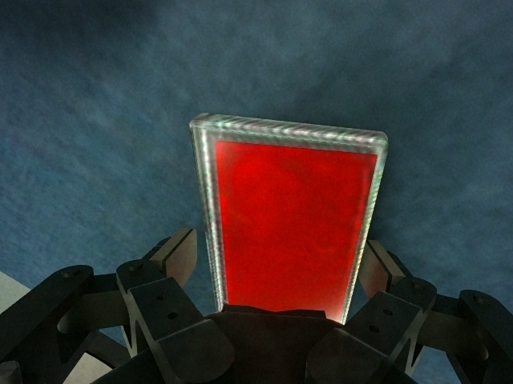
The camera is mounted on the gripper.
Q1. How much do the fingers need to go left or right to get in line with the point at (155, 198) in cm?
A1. Looks like 7.0 cm left.

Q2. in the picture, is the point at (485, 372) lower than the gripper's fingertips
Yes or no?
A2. Yes.

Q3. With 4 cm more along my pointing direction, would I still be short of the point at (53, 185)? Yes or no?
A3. no

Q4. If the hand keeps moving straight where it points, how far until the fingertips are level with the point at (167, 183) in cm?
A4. It's 0.8 cm.

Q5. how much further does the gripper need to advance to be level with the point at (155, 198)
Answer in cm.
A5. About 1.2 cm, forward only.

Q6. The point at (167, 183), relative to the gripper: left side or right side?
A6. Left, judging by the image.

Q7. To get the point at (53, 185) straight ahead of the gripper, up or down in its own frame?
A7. Move the gripper up.

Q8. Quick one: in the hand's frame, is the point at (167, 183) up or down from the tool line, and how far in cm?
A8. It's 3.3 cm up.

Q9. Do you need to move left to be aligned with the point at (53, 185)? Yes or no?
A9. yes

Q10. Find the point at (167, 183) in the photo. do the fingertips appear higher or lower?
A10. In the photo, the fingertips appear lower than the point at (167, 183).

